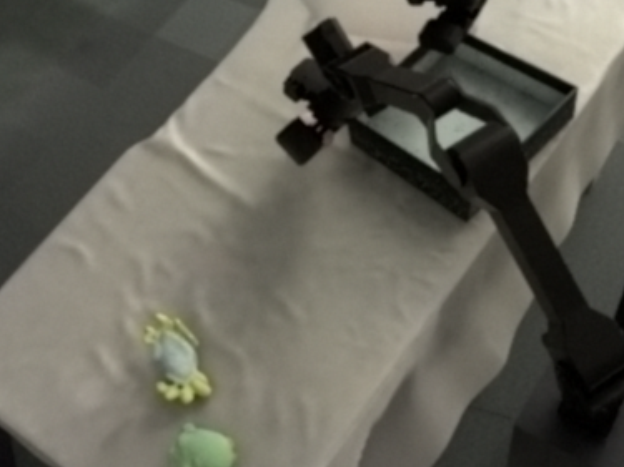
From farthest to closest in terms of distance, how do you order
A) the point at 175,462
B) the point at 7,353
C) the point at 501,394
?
the point at 501,394
the point at 7,353
the point at 175,462

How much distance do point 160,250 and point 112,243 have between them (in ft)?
0.284

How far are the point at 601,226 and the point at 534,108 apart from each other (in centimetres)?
80.7

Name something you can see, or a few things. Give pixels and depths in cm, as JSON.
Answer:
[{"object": "blue-grey yellow toy", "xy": [180, 371], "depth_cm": 115.6}]

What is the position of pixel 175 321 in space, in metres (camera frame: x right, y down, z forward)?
(-0.199, 0.128, 1.192)

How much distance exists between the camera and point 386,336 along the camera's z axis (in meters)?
1.189

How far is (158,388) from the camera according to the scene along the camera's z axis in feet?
3.741

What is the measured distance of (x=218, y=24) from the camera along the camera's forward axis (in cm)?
266.2

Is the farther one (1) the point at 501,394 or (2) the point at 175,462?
(1) the point at 501,394

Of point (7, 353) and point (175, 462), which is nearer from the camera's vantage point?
point (175, 462)

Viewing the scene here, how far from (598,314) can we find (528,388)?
99.0 cm

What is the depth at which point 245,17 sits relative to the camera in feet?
8.725

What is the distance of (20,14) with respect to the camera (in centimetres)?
283.9

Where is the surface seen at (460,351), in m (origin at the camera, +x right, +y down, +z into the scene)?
(0.235, 0.189, 1.323)

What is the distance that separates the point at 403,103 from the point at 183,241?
49.2 centimetres

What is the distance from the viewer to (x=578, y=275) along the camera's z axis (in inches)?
78.89

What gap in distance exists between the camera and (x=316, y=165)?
137.3cm

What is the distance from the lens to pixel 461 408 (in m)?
1.338
